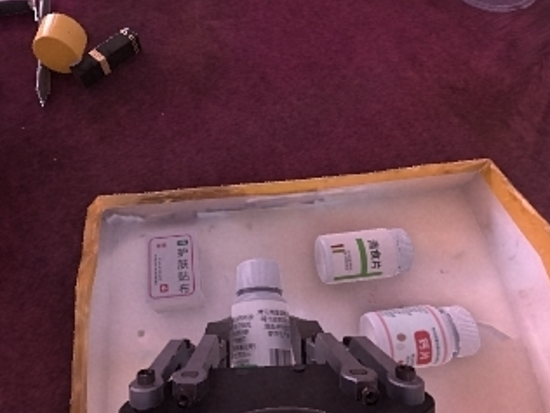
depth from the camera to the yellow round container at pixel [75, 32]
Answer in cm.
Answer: 33
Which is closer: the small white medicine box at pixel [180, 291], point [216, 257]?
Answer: small white medicine box at pixel [180, 291]
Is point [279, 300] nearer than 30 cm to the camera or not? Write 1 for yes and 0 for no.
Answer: 1
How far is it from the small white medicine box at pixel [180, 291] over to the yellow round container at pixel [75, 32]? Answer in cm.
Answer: 27
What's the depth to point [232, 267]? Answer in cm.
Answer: 27
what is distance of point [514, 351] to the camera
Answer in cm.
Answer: 26
